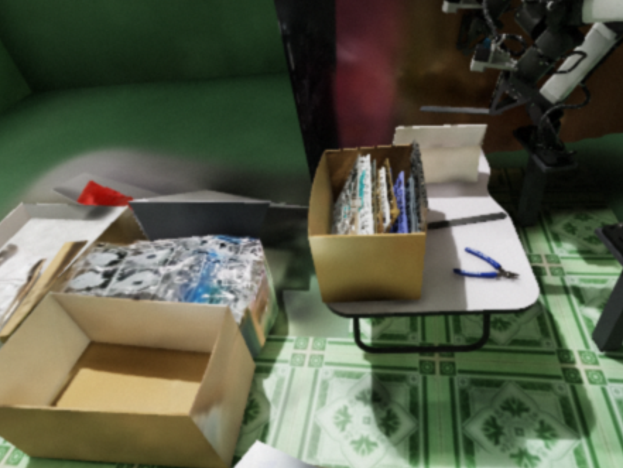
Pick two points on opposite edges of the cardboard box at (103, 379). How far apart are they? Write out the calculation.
Actual size ≈ 33.2 cm
Opposite edges: (98, 460), (110, 297)
Size in pixels = √((110 − 98)² + (460 − 297)²) = 163 px
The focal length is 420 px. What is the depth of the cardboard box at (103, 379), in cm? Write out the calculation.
Depth = focal length × actual size ÷ size in pixels = 420 × 33.2 ÷ 163 = 85.5 cm
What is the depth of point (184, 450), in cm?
78.7
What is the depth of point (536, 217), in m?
1.248
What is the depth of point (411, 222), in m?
0.730
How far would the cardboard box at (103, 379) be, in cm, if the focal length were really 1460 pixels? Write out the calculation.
Depth = focal length × actual size ÷ size in pixels = 1460 × 33.2 ÷ 163 = 297.4 cm
